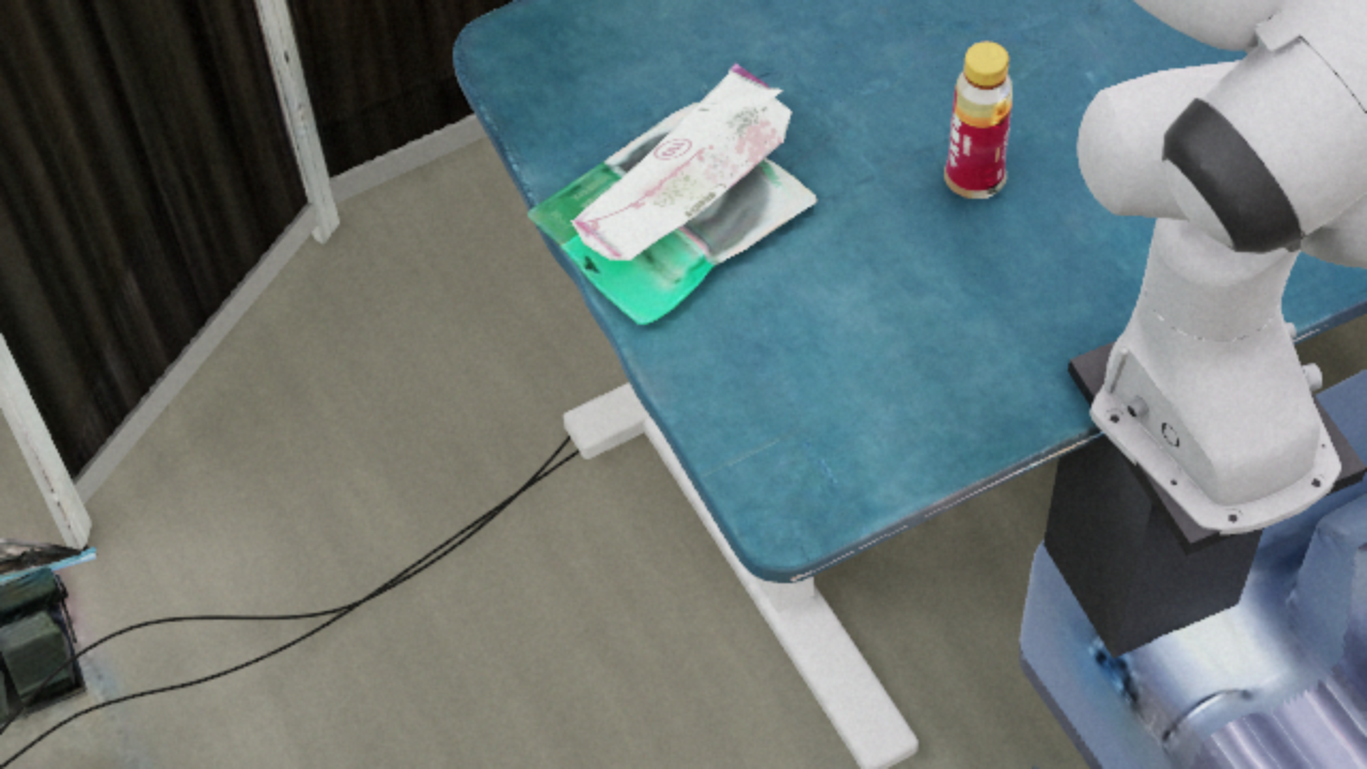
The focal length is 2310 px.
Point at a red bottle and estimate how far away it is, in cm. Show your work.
Position in the image: (979, 148)
Opposite edges: (950, 133), (1007, 138)
Apparent size = √((1007 − 950)² + (138 − 133)²) = 57 px
Real size ≈ 5.1 cm
Depth = focal length × real size ÷ apparent size = 2310 × 5.1 ÷ 57 = 206.7 cm
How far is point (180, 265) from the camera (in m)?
2.78
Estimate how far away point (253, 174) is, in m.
2.84
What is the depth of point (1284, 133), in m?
1.35
